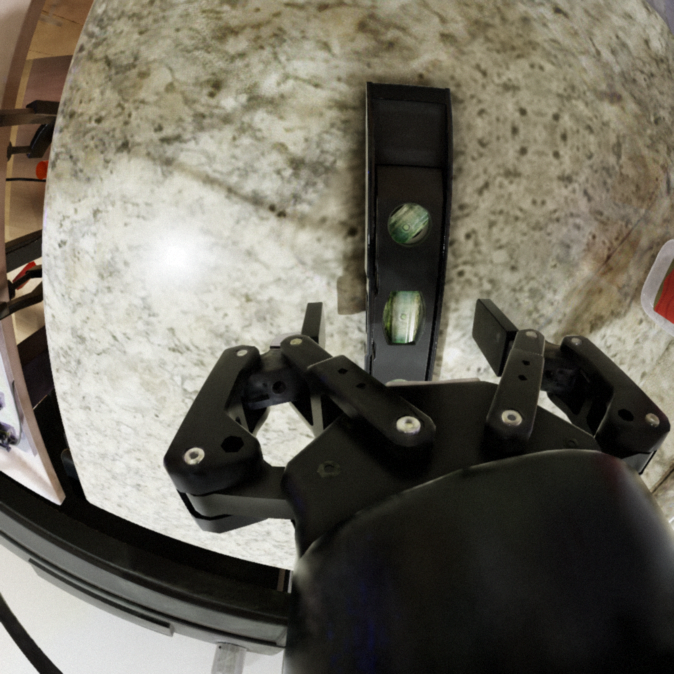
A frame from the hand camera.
Horizontally speaking, is the point at (311,61) right of the tool tip?
Answer:
No.
Lateral offset, tool tip to the point at (420,68)? (in m)
Answer:
Right: 0.009 meters.
Exercise: find the lateral displacement from the fingertips to the point at (143,155). (in m)
Answer:
Left: 0.134 meters.
how much further forward from the gripper tips to the point at (311,61)
(in m)
Answer:
Around 0.014 meters.
Measured only along the gripper's pointing direction, how far away from the fingertips is the point at (143,155)? (in m)
Answer:
Around 0.014 meters.
how far forward along the approach axis is the point at (420,68) relative to the finger tips
(in m)
Answer:
Around 0.014 meters.
